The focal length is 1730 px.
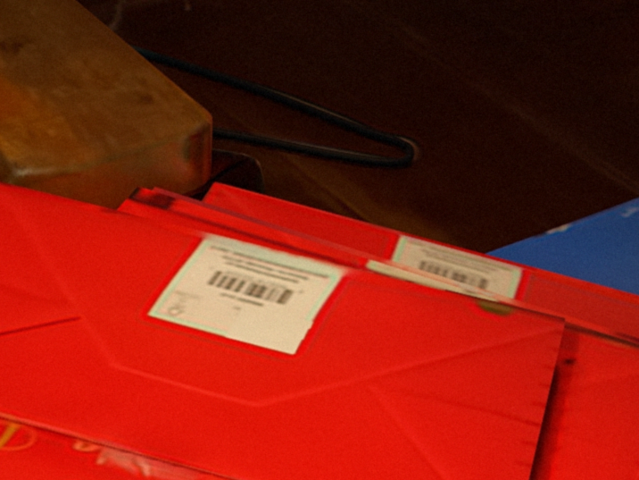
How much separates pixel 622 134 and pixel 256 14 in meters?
0.292

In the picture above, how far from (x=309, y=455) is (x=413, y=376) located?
0.163ft

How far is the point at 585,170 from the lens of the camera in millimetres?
1169

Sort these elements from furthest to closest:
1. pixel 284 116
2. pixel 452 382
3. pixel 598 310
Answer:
pixel 284 116, pixel 598 310, pixel 452 382

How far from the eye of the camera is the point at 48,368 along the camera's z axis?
0.498 meters

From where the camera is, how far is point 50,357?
1.646 ft

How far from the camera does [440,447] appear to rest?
1.599 feet

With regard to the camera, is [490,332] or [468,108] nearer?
[490,332]

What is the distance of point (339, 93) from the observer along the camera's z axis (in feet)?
4.005

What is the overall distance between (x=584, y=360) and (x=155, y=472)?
15.9cm

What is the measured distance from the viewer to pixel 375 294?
0.545m

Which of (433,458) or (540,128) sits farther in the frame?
(540,128)

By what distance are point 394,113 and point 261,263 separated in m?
0.664

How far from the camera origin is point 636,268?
67.0 cm

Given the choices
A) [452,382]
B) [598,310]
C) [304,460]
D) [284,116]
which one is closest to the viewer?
[304,460]

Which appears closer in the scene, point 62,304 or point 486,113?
point 62,304

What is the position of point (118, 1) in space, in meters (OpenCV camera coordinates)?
(-0.151, -0.179, 1.301)

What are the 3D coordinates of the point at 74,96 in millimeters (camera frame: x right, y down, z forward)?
(-90, -53, 639)

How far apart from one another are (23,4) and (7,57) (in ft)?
0.142

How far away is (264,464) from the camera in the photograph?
1.554 feet

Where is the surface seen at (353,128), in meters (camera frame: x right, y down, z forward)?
(0.023, -0.076, 1.174)

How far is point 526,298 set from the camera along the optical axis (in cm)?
60.8

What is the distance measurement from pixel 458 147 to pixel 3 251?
66.7cm
